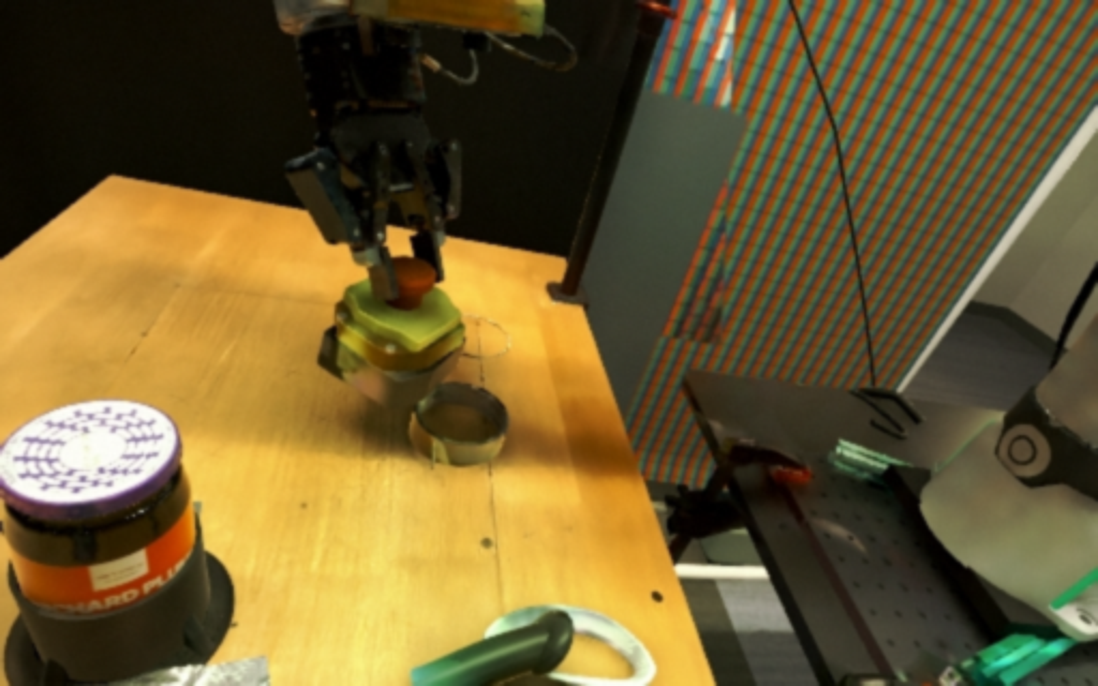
Question: Find the true width of the tape roll. Answer in meters.
Answer: Approx. 0.086 meters

Question: Which is nearer to the camera, would you say: the stop button seen at <417, 326> or the container seen at <114, 554>?
Answer: The container

